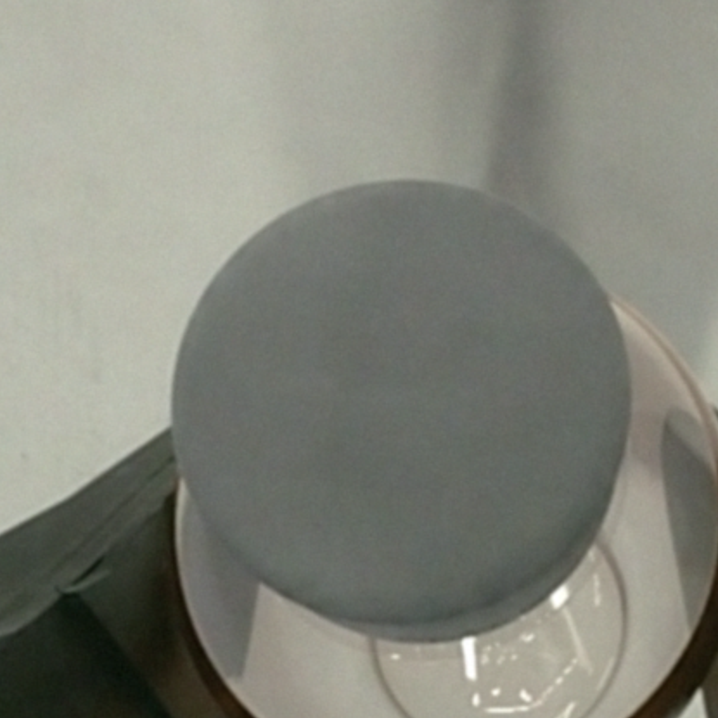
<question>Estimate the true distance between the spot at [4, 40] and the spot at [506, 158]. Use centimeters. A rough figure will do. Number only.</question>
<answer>12</answer>
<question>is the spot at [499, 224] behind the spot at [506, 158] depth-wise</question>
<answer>no</answer>
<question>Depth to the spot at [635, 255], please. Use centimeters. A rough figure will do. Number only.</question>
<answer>27</answer>
